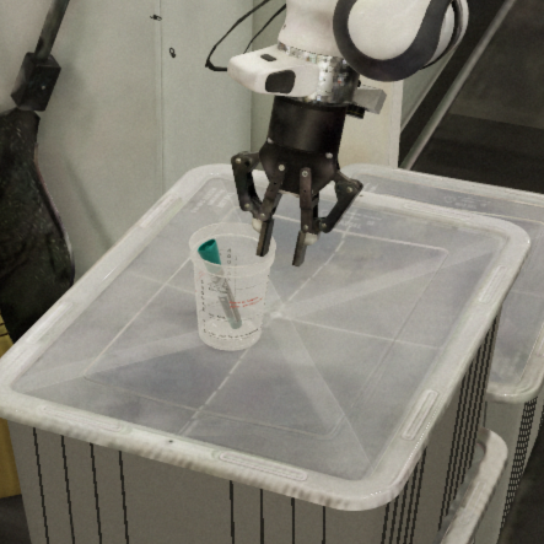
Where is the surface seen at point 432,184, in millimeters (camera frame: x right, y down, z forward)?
(267, -144, 2705)

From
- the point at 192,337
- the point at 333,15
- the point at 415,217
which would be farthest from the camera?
the point at 415,217

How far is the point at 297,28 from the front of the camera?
1601mm

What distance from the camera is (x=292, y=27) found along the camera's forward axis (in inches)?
63.22

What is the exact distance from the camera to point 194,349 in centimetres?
175.0

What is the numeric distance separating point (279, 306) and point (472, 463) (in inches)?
15.97

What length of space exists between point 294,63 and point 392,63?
0.14 metres

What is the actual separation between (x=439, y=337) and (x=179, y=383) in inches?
11.33

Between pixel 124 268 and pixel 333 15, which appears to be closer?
pixel 333 15

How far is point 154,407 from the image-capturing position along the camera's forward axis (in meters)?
1.65

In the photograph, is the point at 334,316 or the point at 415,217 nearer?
the point at 334,316

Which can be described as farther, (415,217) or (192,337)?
(415,217)

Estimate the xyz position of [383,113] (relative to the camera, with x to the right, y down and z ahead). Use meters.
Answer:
(0.192, -0.272, 2.798)

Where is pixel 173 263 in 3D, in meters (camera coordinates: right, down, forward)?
(-0.114, -0.010, 1.895)

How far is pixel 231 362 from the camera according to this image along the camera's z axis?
1.73m

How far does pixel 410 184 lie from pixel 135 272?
93.4cm

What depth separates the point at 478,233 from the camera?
1.96m

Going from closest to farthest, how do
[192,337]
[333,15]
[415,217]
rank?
[333,15] → [192,337] → [415,217]

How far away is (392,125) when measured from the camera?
9.225 feet

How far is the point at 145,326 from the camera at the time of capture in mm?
1781

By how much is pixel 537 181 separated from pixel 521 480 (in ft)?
3.33

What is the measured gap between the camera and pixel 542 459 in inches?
102.00

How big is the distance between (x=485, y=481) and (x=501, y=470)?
0.04 m
